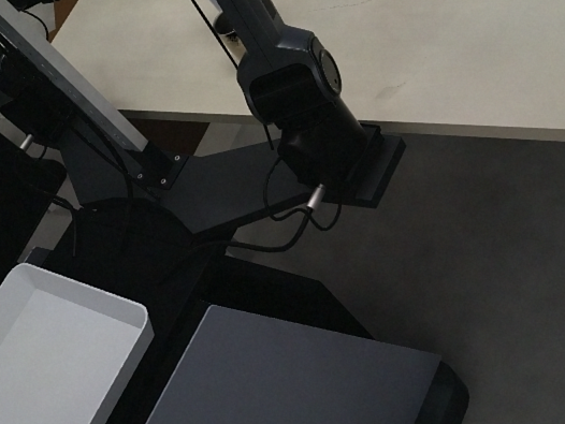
Work out how far the surface at (172, 103) is from the camera's viewpoint. Use mm. Just the number.
Answer:
1278
Work out how far the surface at (192, 246) is from the camera's viewpoint. Use mm. Just the number.
Answer:
1061
Work out how far the surface at (305, 19) is from the camera's viewpoint. Use mm. Just the number.
Answer:
1216
Work out how far the surface at (112, 310) is from the camera's viewpoint. Use mm. Just the number.
Answer:
1045
Work out how far the surface at (20, 408) is from the camera's viewpoint. Use mm. Just the number.
Answer:
1048
Work out how far the surface at (363, 86) is from the camera's viewpoint. Use mm. Just the number.
Answer:
1073
depth of the surface at (99, 420)
Use mm. Just the number.
Answer:
947
